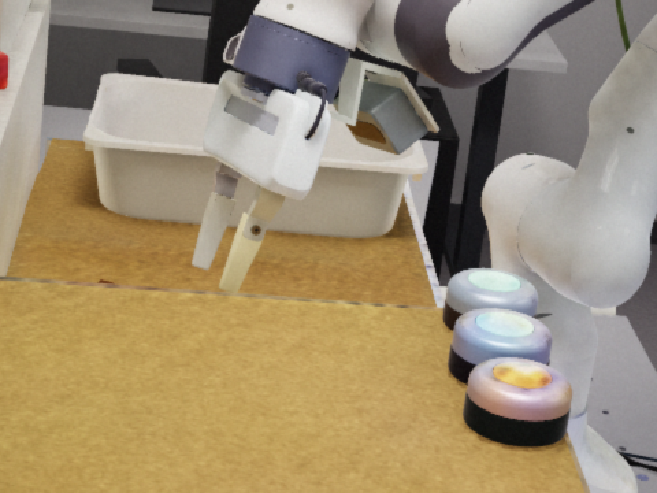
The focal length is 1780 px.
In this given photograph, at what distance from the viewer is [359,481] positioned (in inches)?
44.43

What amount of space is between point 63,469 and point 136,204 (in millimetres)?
1013

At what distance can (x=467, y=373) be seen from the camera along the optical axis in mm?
1265

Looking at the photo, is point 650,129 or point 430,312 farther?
point 650,129

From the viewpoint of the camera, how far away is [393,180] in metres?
2.11

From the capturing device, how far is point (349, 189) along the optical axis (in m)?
2.10

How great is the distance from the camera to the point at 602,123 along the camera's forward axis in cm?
176.7

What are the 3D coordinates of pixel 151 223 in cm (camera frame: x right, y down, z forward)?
(-21.0, -2.7, 210.3)

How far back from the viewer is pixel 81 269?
6.396 ft

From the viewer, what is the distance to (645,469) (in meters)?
2.10

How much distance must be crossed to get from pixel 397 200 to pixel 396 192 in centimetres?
1.7

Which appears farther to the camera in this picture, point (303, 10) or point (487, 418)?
point (303, 10)

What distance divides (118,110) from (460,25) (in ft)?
3.17

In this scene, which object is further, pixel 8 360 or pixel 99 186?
pixel 99 186

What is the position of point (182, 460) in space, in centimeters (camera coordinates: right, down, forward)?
(-9.3, 13.6, 113.1)

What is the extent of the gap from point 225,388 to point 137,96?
3.700 ft

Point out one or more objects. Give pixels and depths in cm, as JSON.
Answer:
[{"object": "light button", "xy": [533, 426], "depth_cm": 118.4}]

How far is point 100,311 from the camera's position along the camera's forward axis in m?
1.33
